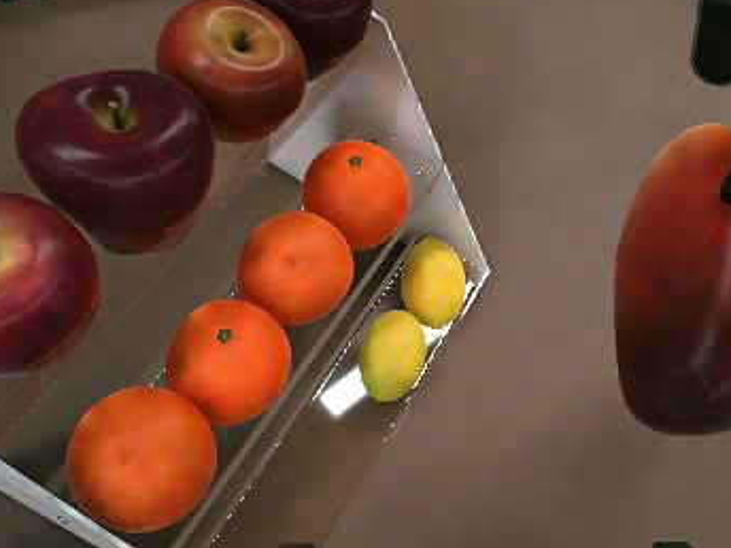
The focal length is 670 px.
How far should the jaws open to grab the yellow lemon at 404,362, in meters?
0.053 m
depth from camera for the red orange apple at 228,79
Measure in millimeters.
345 mm
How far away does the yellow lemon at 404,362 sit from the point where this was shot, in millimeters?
528 mm
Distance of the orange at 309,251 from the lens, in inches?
16.3 in
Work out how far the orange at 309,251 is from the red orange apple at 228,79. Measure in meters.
0.112 m
